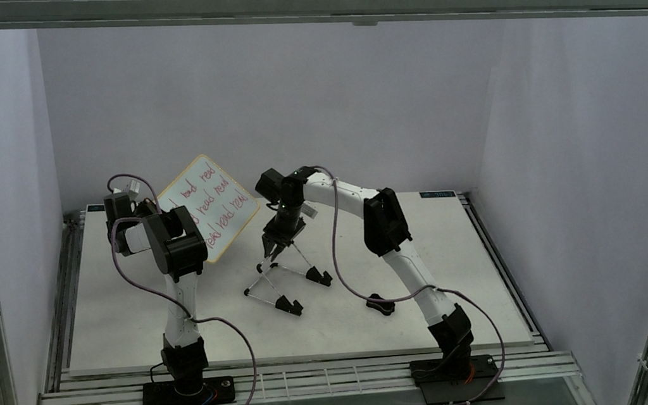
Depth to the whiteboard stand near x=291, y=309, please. Approximately 2.30 m.
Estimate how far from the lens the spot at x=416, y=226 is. 2.67 m or so.
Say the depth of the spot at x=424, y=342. Looks like 2.24 m.
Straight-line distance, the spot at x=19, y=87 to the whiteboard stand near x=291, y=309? About 0.83 m apart.
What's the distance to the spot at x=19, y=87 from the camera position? Maybe 2.06 m.
